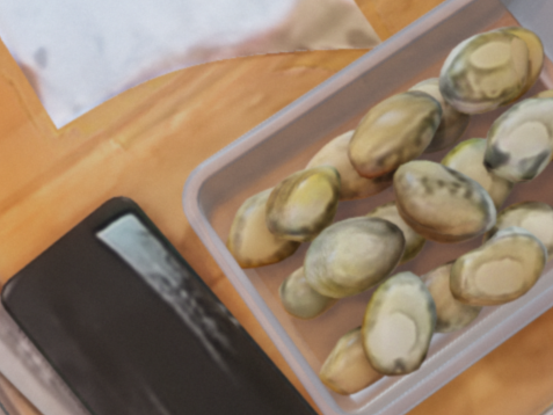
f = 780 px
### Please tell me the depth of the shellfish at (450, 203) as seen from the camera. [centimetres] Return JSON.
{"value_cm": 42.5}

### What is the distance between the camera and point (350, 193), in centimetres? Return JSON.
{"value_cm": 45.9}

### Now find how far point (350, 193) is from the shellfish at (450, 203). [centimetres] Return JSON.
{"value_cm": 6.2}

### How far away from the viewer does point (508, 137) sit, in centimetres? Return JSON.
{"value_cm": 43.5}

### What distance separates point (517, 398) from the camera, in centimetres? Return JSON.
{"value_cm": 44.3}

